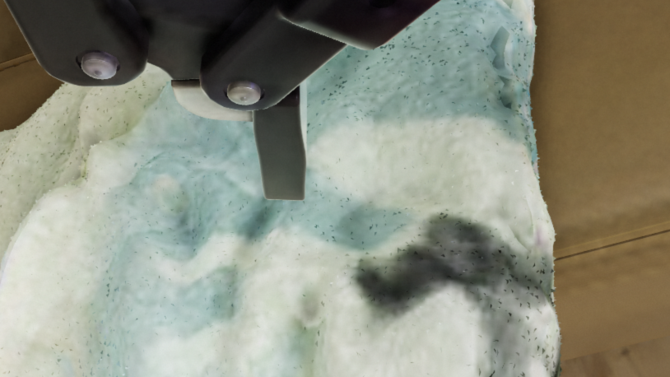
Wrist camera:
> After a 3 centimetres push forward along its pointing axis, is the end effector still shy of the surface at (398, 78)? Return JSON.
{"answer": false}
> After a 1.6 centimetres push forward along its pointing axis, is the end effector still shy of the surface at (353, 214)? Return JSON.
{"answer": true}
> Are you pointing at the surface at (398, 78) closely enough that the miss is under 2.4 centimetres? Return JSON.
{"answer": false}
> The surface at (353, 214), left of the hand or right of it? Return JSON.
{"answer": "left"}
